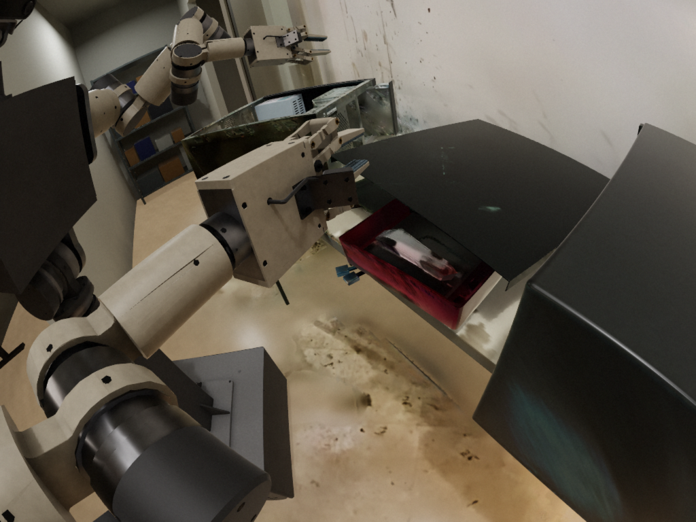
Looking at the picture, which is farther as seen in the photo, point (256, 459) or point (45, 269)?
point (256, 459)

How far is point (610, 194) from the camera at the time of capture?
162 mm

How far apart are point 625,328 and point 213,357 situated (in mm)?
1141

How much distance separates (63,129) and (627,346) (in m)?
0.709

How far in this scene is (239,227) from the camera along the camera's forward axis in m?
0.177

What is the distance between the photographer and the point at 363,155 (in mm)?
462

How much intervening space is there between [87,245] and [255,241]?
200.4cm

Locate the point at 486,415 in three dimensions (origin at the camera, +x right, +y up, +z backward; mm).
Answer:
(116, -130, -214)

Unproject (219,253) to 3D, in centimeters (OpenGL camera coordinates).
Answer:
(-7.3, 0.4, -16.1)

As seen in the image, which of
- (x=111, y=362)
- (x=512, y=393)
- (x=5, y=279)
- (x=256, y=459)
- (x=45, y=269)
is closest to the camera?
(x=111, y=362)

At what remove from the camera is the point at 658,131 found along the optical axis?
24.5cm

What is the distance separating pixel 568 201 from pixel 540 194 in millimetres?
44

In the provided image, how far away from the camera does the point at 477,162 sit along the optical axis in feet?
1.410

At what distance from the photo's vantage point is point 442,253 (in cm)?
36.5

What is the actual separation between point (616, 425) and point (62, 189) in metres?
0.720

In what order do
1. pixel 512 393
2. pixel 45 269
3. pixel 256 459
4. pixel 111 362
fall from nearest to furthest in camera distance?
pixel 111 362 < pixel 512 393 < pixel 45 269 < pixel 256 459

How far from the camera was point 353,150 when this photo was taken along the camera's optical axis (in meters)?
0.483

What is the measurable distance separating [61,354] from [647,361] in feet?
0.816

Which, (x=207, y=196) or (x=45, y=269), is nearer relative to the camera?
(x=207, y=196)

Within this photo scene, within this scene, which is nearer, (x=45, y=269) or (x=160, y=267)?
(x=160, y=267)

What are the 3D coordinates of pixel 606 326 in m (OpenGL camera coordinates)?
(0.111, -0.028, -0.095)

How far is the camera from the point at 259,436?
0.753 m

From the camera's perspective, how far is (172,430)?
0.081 m
